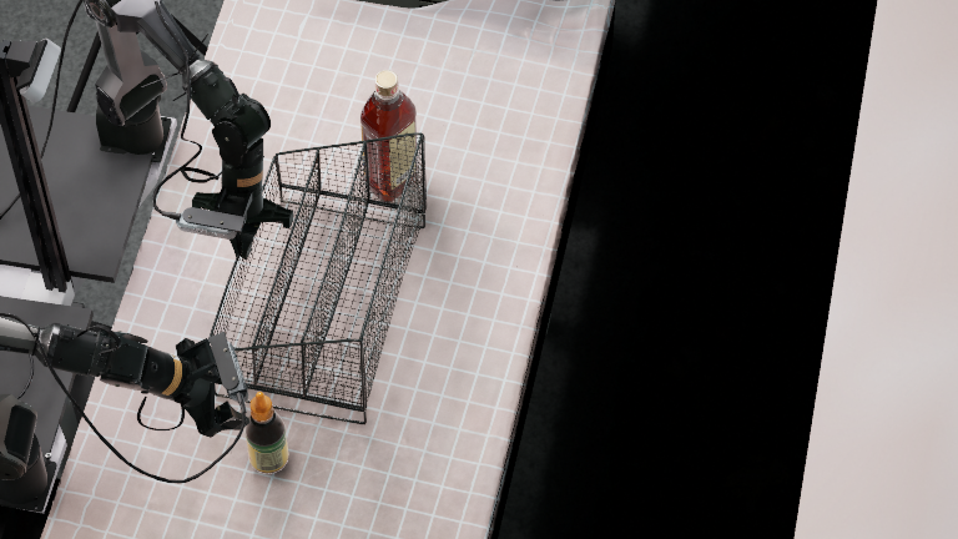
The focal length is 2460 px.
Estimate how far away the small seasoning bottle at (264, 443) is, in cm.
353.2
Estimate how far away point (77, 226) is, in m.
3.66
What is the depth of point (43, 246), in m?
3.53
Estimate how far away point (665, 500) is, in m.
4.29
